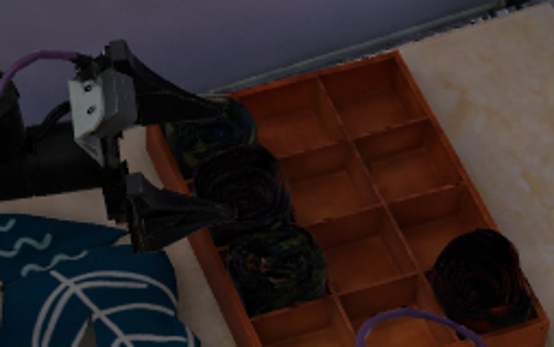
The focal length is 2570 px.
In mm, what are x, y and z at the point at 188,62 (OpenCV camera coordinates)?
(-88, -111, 2567)

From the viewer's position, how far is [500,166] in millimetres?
2491

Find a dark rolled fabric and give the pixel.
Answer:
(467, 278)

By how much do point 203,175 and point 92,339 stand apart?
18.1 cm

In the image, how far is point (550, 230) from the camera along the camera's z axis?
2445 mm

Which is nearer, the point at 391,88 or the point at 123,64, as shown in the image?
the point at 123,64

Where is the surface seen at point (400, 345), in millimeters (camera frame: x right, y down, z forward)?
(112, 157, 2343)

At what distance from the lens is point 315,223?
93.35 inches

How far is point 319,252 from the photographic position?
2319 mm

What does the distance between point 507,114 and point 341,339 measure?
338mm

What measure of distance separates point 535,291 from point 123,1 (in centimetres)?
47.9

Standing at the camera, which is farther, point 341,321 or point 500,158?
point 500,158

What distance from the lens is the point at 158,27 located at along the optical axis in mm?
2506

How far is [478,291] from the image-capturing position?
2.332 metres

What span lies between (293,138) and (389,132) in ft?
0.330

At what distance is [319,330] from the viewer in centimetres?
234.9

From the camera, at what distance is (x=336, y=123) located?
2.458 metres
